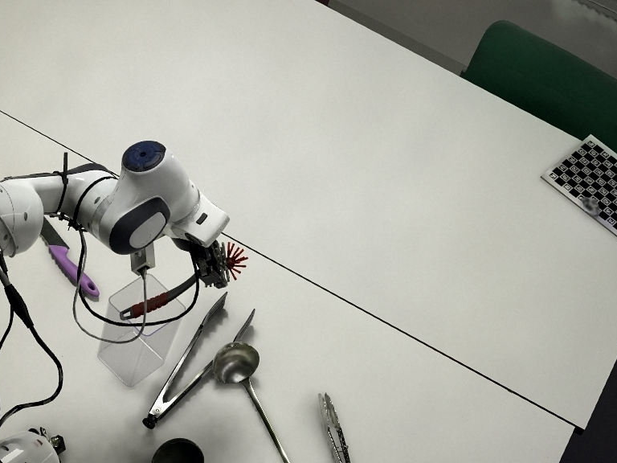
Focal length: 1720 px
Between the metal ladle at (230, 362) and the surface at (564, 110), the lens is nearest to the metal ladle at (230, 362).
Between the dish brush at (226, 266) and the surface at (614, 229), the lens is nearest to the dish brush at (226, 266).
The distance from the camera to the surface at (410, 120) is 3.74 metres.
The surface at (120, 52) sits 3.65 metres from the camera.
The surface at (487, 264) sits 3.53 metres from the camera.
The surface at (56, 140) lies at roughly 3.44 metres from the camera.
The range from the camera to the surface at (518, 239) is 3.60 metres.
